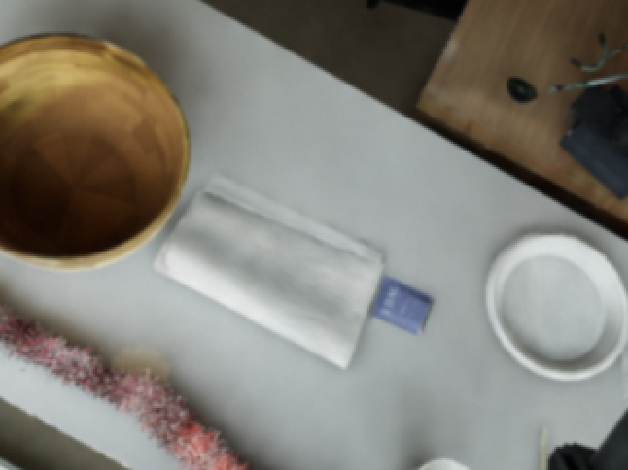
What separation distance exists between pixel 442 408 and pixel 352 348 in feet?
0.512

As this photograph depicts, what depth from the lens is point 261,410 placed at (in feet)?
3.054

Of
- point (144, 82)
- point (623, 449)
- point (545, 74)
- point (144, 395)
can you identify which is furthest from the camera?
point (545, 74)

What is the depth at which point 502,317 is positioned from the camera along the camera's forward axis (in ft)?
3.433

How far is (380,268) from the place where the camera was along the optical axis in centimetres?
103.3

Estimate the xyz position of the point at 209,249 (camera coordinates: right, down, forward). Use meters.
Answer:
(-0.143, 0.021, 0.958)

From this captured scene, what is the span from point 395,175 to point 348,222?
10.9 cm

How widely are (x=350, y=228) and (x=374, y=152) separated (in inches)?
5.13

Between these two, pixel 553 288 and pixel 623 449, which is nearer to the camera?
pixel 623 449

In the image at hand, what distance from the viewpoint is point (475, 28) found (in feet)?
4.275

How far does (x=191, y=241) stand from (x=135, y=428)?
25.9 centimetres

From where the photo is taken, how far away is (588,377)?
106.2 cm

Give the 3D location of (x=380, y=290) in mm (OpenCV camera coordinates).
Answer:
(93, 81, 1029)

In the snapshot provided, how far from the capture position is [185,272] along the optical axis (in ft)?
3.062

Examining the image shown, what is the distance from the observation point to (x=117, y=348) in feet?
2.997

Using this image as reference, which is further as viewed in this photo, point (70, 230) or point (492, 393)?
point (492, 393)

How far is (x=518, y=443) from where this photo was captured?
3.285 feet
